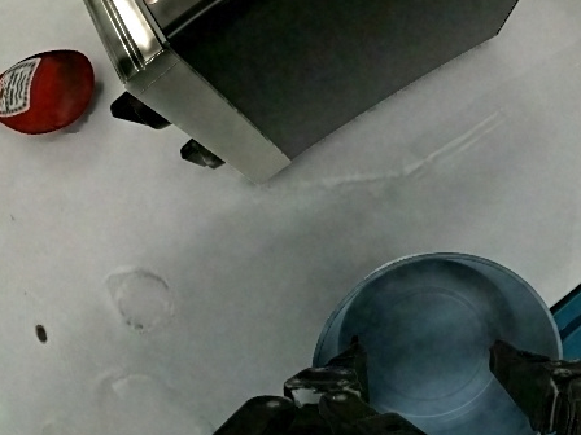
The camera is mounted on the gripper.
Q1. Up or down in my own frame, to aim at the red ketchup bottle?
A1. up

Q2. Is the red ketchup bottle located on the left relative to the gripper in this image?
A2. yes

Q3. How far is the red ketchup bottle beyond where the jaws currently end, along the gripper axis?
A3. 4.1 cm

